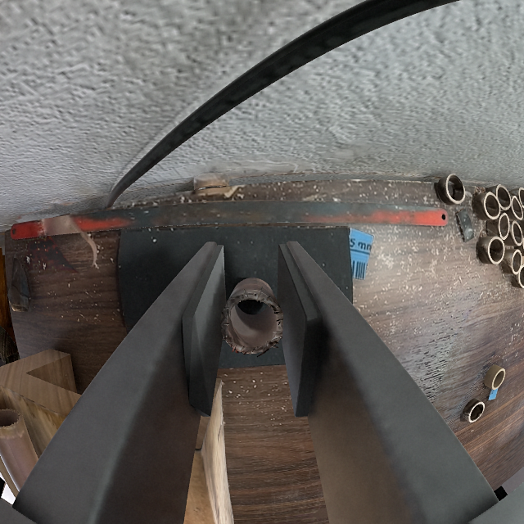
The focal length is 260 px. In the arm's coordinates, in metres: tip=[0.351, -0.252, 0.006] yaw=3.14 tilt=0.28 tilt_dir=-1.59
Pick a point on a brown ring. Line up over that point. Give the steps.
Brown ring: at (497, 243)
Where the gripper would land: (252, 273)
Error right in the image ≈ 0.180 m
Error up in the image ≈ 0.018 m
Image right, in the arm's axes = (cos(yaw), sin(yaw)) = (cos(3.14), sin(3.14)) = (-1.000, 0.002)
Image up, in the arm's axes = (-sin(yaw), cos(yaw)) = (-0.002, -1.000)
Move = error right × image right + error up × image up = 0.180 × (-1.000, 0.002) + 0.018 × (-0.002, -1.000) = (-0.180, -0.018) m
Goal = tip + move = (0.351, -0.252) + (-0.180, -0.018) = (0.171, -0.270) m
Length of the move = √((-0.180)² + (-0.018)²) = 0.181 m
Lined up before moving (within 0.02 m)? 0.181 ≥ 0.02, so no
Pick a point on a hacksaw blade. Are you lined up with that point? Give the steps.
Hacksaw blade: at (366, 211)
Where the gripper would land: (252, 273)
Error right in the image ≈ 0.064 m
Error up in the image ≈ 0.034 m
Image right, in the arm's axes = (cos(yaw), sin(yaw)) = (cos(3.14), sin(3.14)) = (-1.000, 0.002)
Image up, in the arm's axes = (-sin(yaw), cos(yaw)) = (-0.002, -1.000)
Move = error right × image right + error up × image up = 0.064 × (-1.000, 0.002) + 0.034 × (-0.002, -1.000) = (-0.064, -0.034) m
Goal = tip + move = (0.351, -0.252) + (-0.064, -0.034) = (0.287, -0.286) m
Length of the move = √((-0.064)² + (-0.034)²) = 0.072 m
Lined up (within 0.02 m)? 0.072 ≥ 0.02, so no
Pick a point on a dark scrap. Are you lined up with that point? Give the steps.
Dark scrap: at (21, 304)
Where the gripper would land: (252, 273)
Error right in the image ≈ -0.171 m
Error up in the image ≈ -0.023 m
Image right, in the arm's axes = (cos(yaw), sin(yaw)) = (cos(3.14), sin(3.14)) = (-1.000, 0.002)
Image up, in the arm's axes = (-sin(yaw), cos(yaw)) = (-0.002, -1.000)
Move = error right × image right + error up × image up = -0.171 × (-1.000, 0.002) + (-0.023) × (-0.002, -1.000) = (0.171, 0.023) m
Goal = tip + move = (0.351, -0.252) + (0.171, 0.023) = (0.522, -0.229) m
Length of the move = √(0.171² + 0.023²) = 0.173 m
Lined up (within 0.02 m)? 0.173 ≥ 0.02, so no
